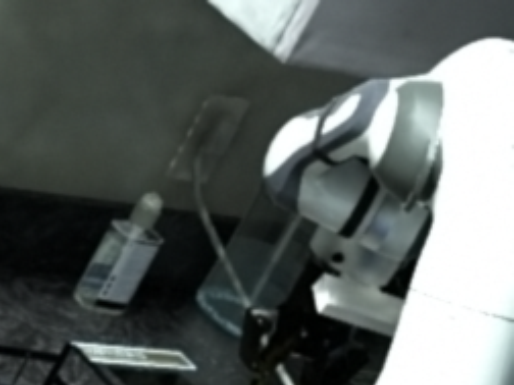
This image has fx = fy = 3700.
The estimated width of the small clear bottle @ x=117, y=286 is 0.06 m.
As far as I can tell, the small clear bottle @ x=117, y=286 is 4.20 m from the camera.
Physically, the small clear bottle @ x=117, y=286 is about 0.15 m in length.
